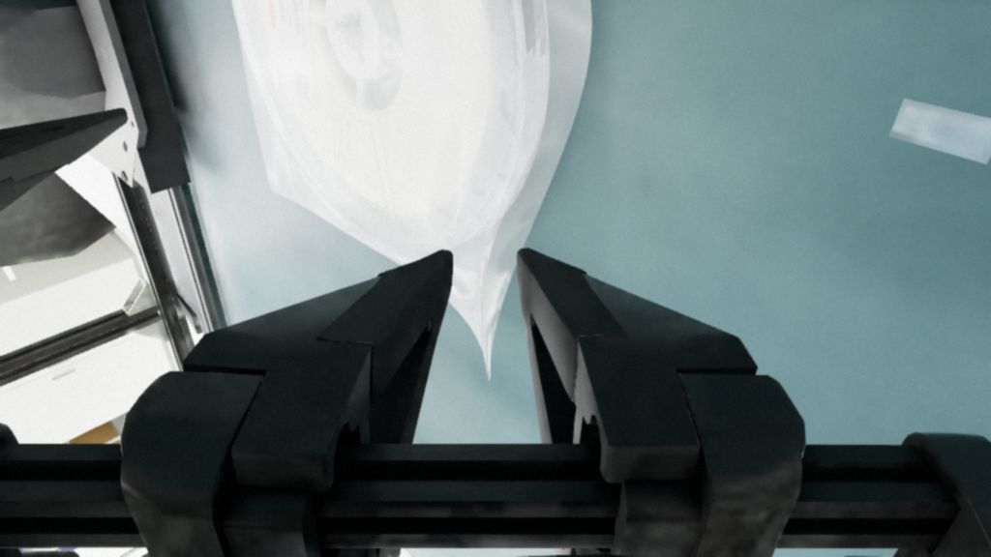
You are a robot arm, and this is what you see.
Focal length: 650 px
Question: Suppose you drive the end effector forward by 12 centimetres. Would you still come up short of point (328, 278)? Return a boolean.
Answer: True

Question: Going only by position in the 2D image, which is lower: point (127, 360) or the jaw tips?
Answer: In the 2D image, point (127, 360) appears lower than the jaw tips.

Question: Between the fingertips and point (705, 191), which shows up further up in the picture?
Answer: In the picture, point (705, 191) appears further up.

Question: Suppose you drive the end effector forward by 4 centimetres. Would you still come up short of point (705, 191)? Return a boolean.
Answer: False

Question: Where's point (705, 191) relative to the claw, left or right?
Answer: Right.

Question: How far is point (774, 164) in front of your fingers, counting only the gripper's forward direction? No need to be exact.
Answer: Approximately 1 centimetre.

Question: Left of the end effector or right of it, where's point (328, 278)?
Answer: Left, no doubt.

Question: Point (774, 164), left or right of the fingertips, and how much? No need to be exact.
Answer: Roughly 7 centimetres to the right.

